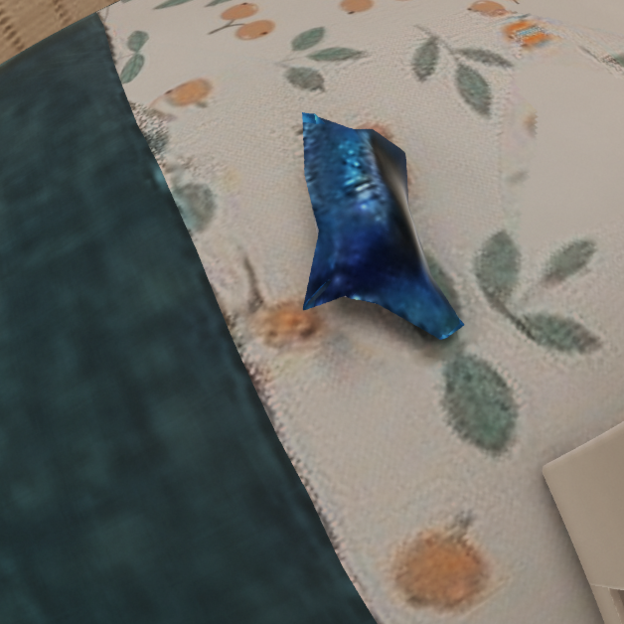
From the camera's point of view, how much farther is the spot at pixel [7, 258] than the blue packet at [368, 169]? (Unit: centimetres) Return JSON.
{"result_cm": 5.3}
Tell me how far it is between the spot at pixel [26, 338] and the spot at pixel [84, 584]. (Unit: centimetres) Return JSON.
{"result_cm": 10.4}
Using depth, how far is the blue packet at [368, 169] from the spot at pixel [7, 258]? (Unit: centimetres) Return JSON.
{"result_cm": 17.6}
the depth at the spot at pixel [26, 338]? (Unit: centimetres) Return JSON.
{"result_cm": 18.9}
Checking: how far is the spot at pixel [230, 463] from my camera right now? (Unit: centimetres) Return JSON.
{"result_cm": 15.8}
Tell me the distance between the camera and the spot at pixel [106, 66]. (Unit: centimetres) Return JSON.
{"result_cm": 27.2}
Say the depth of the spot at pixel [158, 519]. (Unit: centimetres) Return JSON.
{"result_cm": 15.2}
